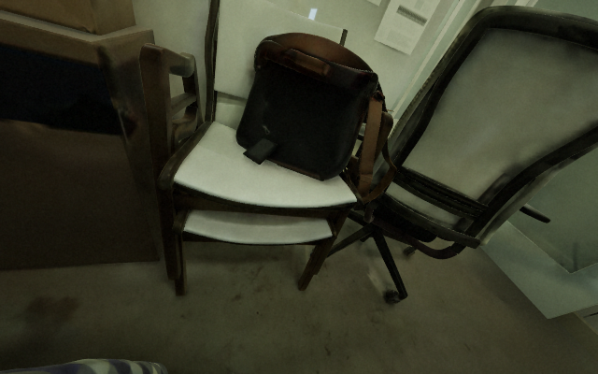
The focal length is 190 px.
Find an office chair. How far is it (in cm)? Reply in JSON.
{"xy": [492, 98], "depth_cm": 51.3}
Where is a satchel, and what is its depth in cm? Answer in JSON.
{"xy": [320, 107], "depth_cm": 55.1}
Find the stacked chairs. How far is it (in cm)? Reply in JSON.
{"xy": [296, 230], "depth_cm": 60.1}
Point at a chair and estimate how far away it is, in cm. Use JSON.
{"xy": [233, 176], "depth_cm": 46.3}
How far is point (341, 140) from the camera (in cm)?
51.0
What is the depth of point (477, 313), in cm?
106.8
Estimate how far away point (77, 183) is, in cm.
51.1
